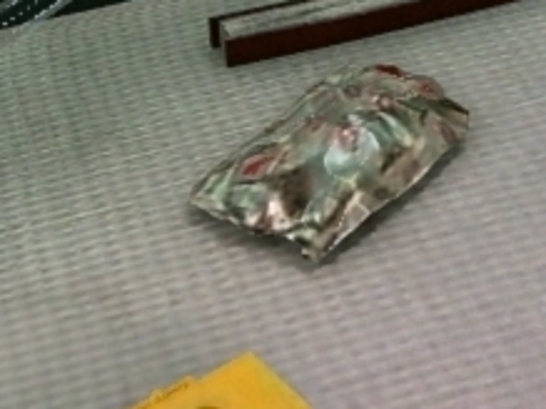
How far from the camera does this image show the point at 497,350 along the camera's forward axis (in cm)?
60.7

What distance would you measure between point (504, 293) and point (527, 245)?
3.7 cm

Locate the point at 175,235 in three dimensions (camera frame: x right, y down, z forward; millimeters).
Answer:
(-50, 16, 682)

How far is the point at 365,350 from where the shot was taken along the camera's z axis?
2.007 ft

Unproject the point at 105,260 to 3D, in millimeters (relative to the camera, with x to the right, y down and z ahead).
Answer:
(-84, 28, 670)

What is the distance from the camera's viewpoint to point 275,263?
0.66 meters

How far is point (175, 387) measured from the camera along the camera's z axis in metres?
0.59

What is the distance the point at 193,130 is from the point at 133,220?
3.23 inches

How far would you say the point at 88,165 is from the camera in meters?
0.73

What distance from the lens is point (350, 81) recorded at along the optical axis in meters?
0.76

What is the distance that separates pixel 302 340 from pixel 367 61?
23.6cm

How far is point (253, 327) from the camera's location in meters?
0.63

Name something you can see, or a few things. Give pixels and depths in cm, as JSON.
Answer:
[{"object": "packet", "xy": [365, 110], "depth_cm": 71.2}]

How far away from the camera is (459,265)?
653 millimetres
